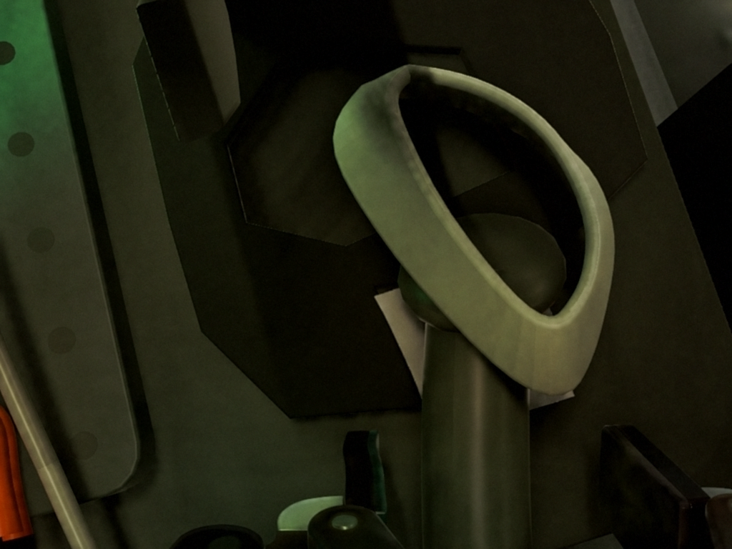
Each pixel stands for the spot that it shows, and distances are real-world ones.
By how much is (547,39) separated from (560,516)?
0.13m

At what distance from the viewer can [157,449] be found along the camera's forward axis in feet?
0.59

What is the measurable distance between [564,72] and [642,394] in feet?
0.29

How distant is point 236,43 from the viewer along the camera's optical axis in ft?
0.65

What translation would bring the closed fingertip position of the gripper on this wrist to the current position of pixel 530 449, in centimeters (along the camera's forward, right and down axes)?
(2.0, 1.5, 0.2)

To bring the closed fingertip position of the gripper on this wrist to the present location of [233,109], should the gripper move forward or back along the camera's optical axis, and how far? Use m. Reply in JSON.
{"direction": "back", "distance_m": 0.044}

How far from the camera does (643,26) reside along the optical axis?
3.766ft

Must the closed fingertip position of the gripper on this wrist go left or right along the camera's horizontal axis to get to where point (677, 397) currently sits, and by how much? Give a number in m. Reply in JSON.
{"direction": "right", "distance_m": 0.054}

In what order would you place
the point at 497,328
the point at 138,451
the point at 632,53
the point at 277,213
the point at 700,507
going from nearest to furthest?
the point at 700,507, the point at 497,328, the point at 138,451, the point at 277,213, the point at 632,53

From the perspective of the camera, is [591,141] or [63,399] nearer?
[63,399]

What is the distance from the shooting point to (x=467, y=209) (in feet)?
0.63

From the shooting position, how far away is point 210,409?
183 mm

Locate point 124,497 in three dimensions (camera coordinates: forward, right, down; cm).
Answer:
(17.9, -5.9, 5.5)

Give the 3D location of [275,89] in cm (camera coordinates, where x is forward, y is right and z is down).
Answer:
(20.0, -2.5, -5.1)

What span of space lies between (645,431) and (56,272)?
0.15 meters

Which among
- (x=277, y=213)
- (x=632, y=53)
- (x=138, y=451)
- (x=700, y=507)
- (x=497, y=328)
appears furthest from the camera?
(x=632, y=53)

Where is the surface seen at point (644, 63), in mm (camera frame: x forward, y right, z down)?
(1136, 436, -329)

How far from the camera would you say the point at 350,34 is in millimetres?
199

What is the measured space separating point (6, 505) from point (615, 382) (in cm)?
14.8

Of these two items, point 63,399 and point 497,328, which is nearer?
point 497,328

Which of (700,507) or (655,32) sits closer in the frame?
(700,507)

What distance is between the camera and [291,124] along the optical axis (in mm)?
199

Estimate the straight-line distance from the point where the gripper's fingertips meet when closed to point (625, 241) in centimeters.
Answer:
7.5

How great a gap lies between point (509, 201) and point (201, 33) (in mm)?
107

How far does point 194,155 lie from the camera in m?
0.19

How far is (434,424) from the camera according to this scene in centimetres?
16.4

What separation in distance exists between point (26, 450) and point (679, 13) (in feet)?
4.04
